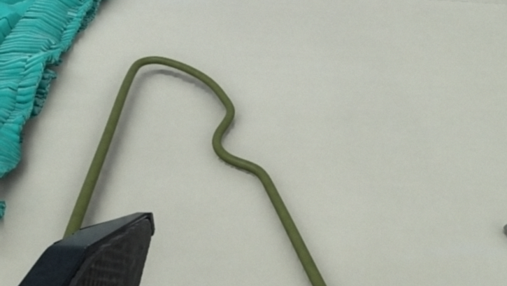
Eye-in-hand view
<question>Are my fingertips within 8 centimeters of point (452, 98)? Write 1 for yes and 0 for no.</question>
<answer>0</answer>
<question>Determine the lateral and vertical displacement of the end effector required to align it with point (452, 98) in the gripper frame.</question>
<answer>right: 7.3 centimeters, then down: 1.9 centimeters</answer>
